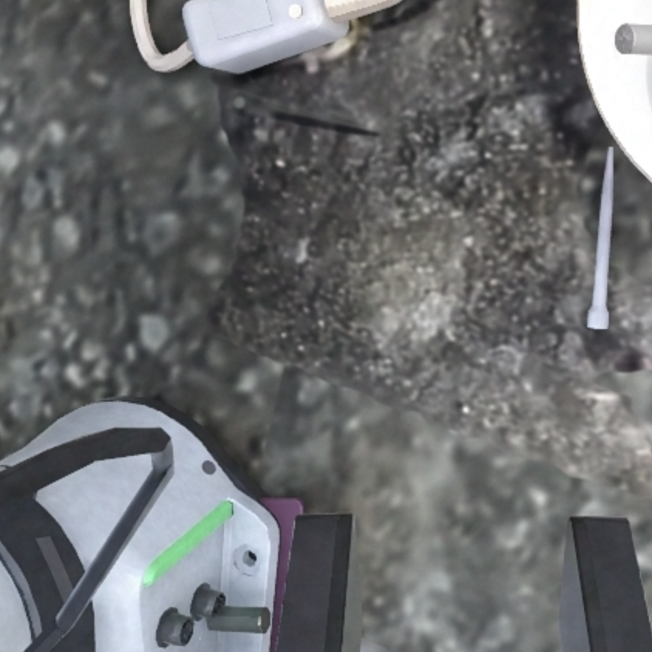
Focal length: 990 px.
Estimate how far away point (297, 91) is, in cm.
53.5
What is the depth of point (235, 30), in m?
0.492
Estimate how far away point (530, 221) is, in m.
0.497
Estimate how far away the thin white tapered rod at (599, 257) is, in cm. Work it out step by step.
Physical size ≈ 7.1 cm
Opposite edges: (597, 328), (603, 181)
Apparent size = sqrt((603 - 597)^2 + (328 - 181)^2) = 147 px
Depth = focal length * physical size / apparent size = 990 * 7.1 / 147 = 47.8 cm
